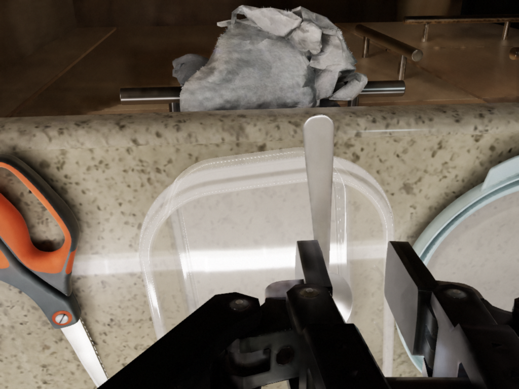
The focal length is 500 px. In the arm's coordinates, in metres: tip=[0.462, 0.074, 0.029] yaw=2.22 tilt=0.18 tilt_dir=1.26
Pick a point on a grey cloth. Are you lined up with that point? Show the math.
Grey cloth: pixel (288, 69)
Going straight down, the gripper lands at: (313, 189)
Error right in the image ≈ 0.007 m, ignoring height (the point only appears left of the landing spot because of the viewpoint)
Error up in the image ≈ 0.031 m
Image right, in the arm's axes = (cos(yaw), sin(yaw)) = (cos(2.22), sin(2.22)) = (-0.605, 0.797)
Image up, in the arm's axes = (-sin(yaw), cos(yaw)) = (-0.797, -0.605)
Move = error right × image right + error up × image up = 0.007 × (-0.605, 0.797) + 0.031 × (-0.797, -0.605) = (-0.029, -0.013) m
New position = tip + move = (0.462, 0.074) + (-0.029, -0.013) = (0.433, 0.061) m
Distance to move = √((-0.029)² + (-0.013)²) = 0.032 m
Lined up (within 0.02 m)? 0.032 ≥ 0.02, so no
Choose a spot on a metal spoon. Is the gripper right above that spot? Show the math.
Metal spoon: pixel (322, 171)
Going straight down, the gripper lands at: (313, 189)
Error right in the image ≈ 0.002 m
Error up in the image ≈ 0.011 m
Image right, in the arm's axes = (cos(yaw), sin(yaw)) = (cos(2.22), sin(2.22)) = (-0.605, 0.797)
Image up, in the arm's axes = (-sin(yaw), cos(yaw)) = (-0.797, -0.605)
Move = error right × image right + error up × image up = 0.002 × (-0.605, 0.797) + 0.011 × (-0.797, -0.605) = (-0.010, -0.005) m
New position = tip + move = (0.462, 0.074) + (-0.010, -0.005) = (0.452, 0.069) m
Distance to move = √((-0.010)² + (-0.005)²) = 0.011 m
Lined up (within 0.02 m)? 0.011 < 0.02, so yes
